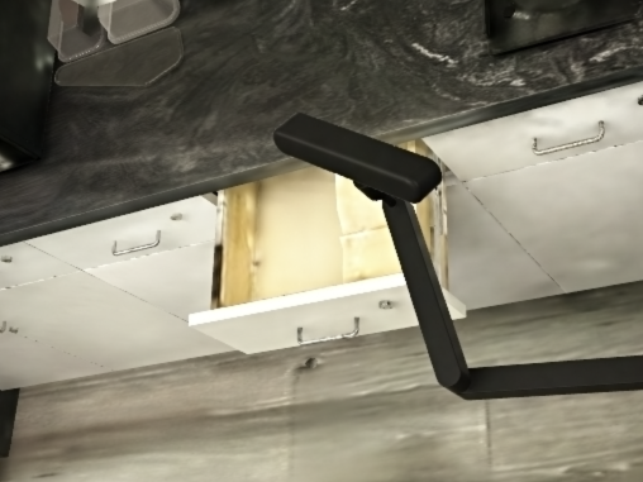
Query: The clear plastic container at pixel x=76, y=19: more than 2.7 meters from the lens or not?
Result: No
Query: Am I right that the clear plastic lid at pixel x=119, y=65 is closer to the camera than the spot at x=556, y=86, or not?
Result: No
Query: Compare the depth of the spot at x=457, y=146 and the spot at x=337, y=364; which is closer to the camera? Reply in plain English.
Result: Out of the spot at x=457, y=146 and the spot at x=337, y=364, closest to the camera is the spot at x=457, y=146.
